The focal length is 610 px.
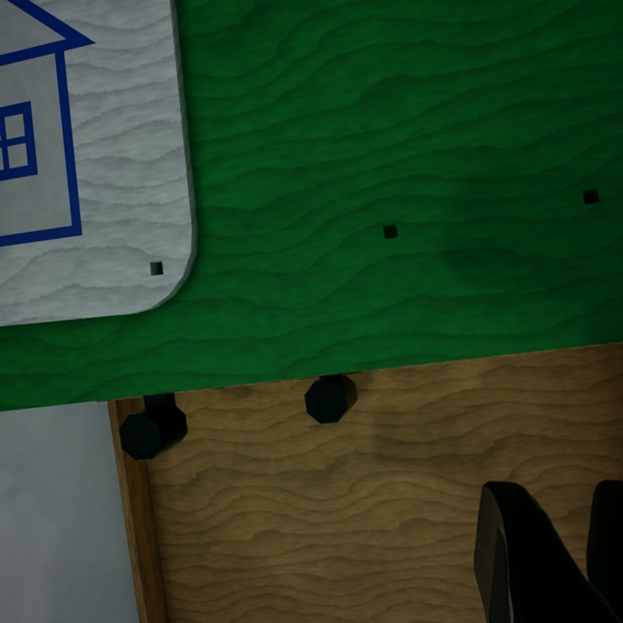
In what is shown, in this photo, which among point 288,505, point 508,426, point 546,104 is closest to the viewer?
point 546,104

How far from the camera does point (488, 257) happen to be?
5.46 inches

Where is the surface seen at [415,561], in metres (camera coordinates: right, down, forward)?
(0.042, 0.100, 0.244)

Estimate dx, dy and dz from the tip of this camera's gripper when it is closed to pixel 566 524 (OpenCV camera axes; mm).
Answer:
(49, 38, 109)

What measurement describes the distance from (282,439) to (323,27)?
16.5cm

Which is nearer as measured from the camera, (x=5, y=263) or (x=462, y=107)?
(x=462, y=107)

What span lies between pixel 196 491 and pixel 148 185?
0.158 m

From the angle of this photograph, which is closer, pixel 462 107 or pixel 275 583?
pixel 462 107

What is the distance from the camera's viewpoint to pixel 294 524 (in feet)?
0.844

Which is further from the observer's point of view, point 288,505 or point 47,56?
point 288,505

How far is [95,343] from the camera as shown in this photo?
0.549ft

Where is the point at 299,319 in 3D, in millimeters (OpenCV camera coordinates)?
(-3, 2, 151)

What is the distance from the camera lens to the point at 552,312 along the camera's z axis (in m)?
0.135

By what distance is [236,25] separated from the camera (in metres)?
0.153

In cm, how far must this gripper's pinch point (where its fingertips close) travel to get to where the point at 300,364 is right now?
6.4

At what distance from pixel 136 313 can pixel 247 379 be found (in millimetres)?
35

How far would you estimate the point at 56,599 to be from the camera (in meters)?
0.310

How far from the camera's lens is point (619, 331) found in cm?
13.2

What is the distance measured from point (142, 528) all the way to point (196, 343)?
0.469 feet

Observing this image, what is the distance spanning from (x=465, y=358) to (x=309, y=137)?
6.5 centimetres

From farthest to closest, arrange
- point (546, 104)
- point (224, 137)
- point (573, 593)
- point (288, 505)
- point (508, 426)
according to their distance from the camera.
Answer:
point (288, 505), point (508, 426), point (224, 137), point (546, 104), point (573, 593)

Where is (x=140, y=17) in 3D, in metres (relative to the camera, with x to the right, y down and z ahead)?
(-0.043, -0.075, 0.156)

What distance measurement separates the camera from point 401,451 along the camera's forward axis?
9.59 inches

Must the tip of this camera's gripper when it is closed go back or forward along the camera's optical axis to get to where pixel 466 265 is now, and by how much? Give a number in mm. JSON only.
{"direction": "forward", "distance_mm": 21}

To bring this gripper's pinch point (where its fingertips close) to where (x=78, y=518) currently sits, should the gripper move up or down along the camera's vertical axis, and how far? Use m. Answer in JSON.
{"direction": "down", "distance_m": 0.062}

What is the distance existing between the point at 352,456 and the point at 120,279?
0.426ft

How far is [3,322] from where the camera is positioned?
0.562ft
